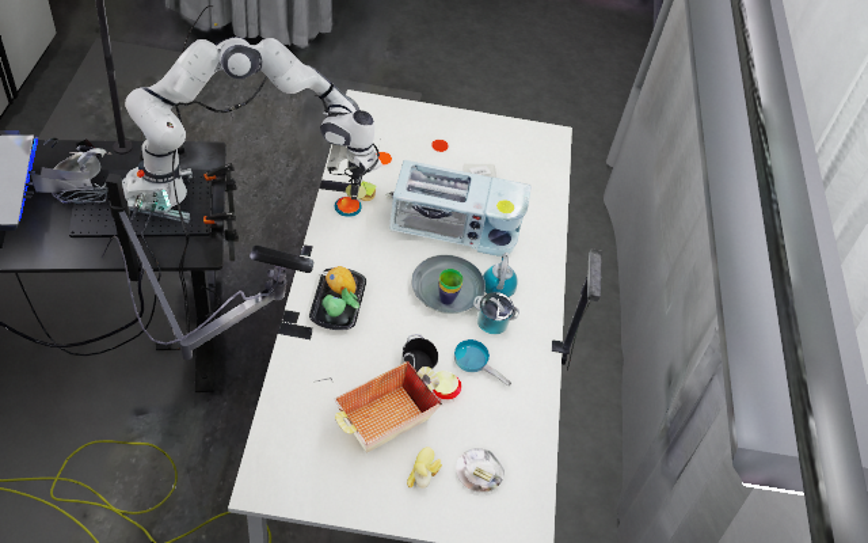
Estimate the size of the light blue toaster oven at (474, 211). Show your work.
True span: about 44.4 cm
Opposite edges: (393, 196), (522, 221)
Apparent span = sqrt((522 - 393)^2 + (221 - 196)^2) = 131 px
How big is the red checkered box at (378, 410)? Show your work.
True span: about 33.4 cm
Opposite edges: (341, 430), (439, 380)
Apparent span = sqrt((439 - 341)^2 + (430 - 380)^2) = 110 px
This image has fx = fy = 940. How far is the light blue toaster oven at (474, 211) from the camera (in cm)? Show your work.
Distance from the camera = focal length * true span / apparent span = 940 * 44.4 / 131 = 318.6 cm
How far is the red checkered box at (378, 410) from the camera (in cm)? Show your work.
Distance from the camera = focal length * true span / apparent span = 940 * 33.4 / 110 = 285.4 cm
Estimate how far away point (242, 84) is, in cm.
489.6
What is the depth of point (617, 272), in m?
4.367
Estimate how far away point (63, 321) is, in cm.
385.6
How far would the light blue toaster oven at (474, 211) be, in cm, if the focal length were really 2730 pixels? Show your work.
Distance from the camera = focal length * true span / apparent span = 2730 * 44.4 / 131 = 925.3 cm
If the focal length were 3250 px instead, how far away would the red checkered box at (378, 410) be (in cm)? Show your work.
Distance from the camera = focal length * true span / apparent span = 3250 * 33.4 / 110 = 986.8 cm
